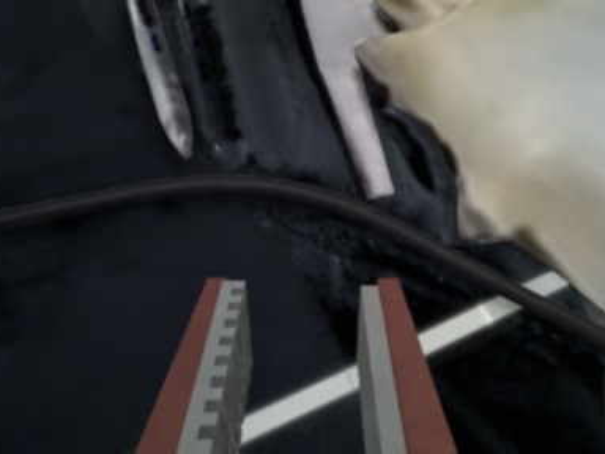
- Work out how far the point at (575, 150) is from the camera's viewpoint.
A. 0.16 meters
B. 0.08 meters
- A.
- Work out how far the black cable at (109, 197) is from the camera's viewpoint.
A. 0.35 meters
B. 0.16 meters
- B.
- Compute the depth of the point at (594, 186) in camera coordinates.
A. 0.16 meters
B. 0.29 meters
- A.
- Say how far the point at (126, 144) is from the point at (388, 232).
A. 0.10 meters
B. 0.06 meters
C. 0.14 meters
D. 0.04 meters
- A.
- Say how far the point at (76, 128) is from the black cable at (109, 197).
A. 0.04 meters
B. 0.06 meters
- A.
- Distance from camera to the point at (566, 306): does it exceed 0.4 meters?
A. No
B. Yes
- A.
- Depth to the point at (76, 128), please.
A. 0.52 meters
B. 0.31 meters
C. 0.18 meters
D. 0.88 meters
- C.
